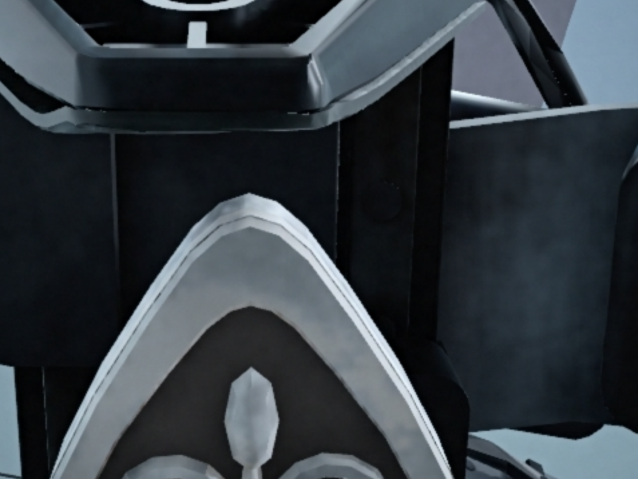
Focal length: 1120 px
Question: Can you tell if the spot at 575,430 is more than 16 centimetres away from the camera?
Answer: Yep

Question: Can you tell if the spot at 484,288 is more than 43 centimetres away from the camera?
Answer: Nope

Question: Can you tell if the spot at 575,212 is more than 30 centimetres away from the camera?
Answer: Nope

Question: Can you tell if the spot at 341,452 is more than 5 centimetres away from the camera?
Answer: Yep

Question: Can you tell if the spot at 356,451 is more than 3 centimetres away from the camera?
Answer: Yep

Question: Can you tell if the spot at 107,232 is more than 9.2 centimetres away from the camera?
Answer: Yep

